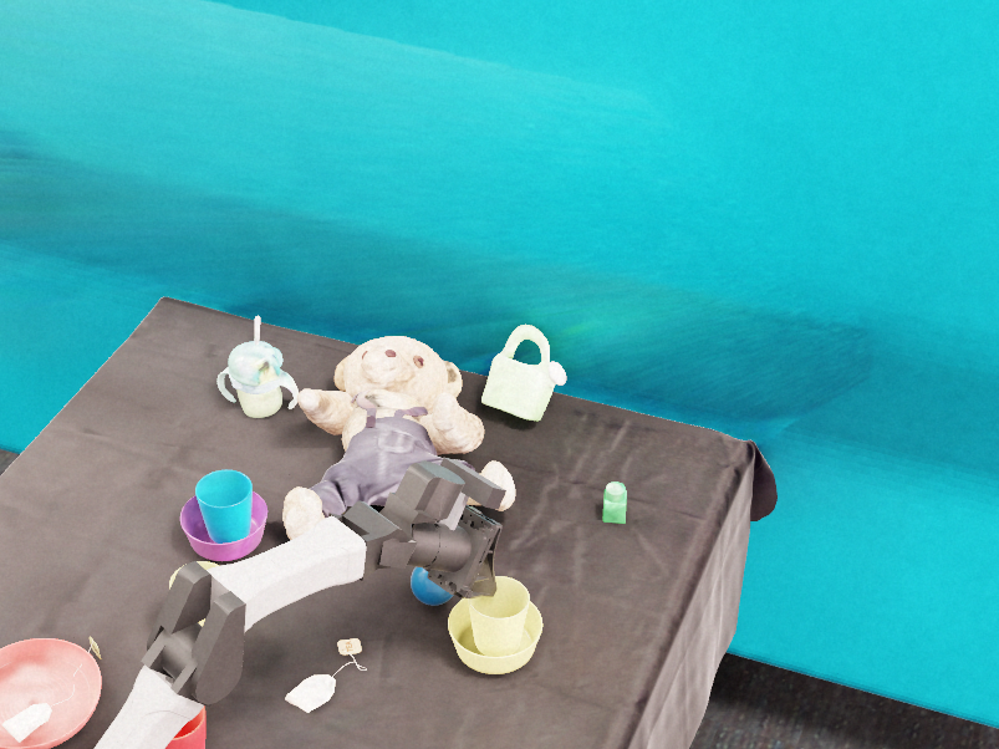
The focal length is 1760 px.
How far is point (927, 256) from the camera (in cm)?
216.6
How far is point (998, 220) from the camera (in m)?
2.095
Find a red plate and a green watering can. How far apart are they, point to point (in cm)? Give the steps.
Red plate: pixel (15, 666), depth ~ 225.3 cm
Green watering can: pixel (504, 392), depth ~ 253.7 cm
Gap across the image ~ 74.5 cm
Depth gap = 253.7 - 225.3 = 28.4 cm
Total distance = sqrt(gap across the image**2 + depth gap**2) = sqrt(74.5**2 + 28.4**2) = 79.7 cm
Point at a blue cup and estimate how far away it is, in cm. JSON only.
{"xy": [235, 497], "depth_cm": 241.2}
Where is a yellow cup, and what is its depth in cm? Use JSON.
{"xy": [493, 621], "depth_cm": 214.1}
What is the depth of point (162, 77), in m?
2.485
